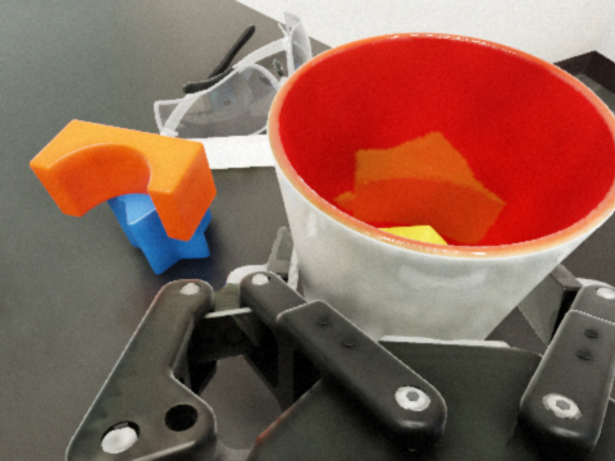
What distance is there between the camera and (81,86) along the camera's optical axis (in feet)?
1.054

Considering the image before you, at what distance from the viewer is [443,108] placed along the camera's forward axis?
152mm

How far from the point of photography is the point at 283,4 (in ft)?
3.421

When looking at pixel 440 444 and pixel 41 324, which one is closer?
pixel 440 444

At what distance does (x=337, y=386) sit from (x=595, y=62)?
2074 mm

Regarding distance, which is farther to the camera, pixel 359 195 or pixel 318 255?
pixel 359 195

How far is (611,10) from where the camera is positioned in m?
1.542

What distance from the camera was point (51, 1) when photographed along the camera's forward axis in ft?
1.357

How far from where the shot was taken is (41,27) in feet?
1.251

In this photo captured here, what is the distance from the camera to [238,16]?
0.387 meters

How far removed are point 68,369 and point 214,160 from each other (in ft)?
0.439

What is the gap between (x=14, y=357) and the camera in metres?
0.189

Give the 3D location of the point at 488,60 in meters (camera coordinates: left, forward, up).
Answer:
(-0.057, 0.136, 0.054)

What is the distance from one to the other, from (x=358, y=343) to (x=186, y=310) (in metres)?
0.044

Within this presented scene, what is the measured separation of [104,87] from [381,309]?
0.296 m

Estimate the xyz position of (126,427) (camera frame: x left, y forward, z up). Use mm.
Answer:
(31, 73, -33)

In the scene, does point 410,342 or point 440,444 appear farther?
point 410,342

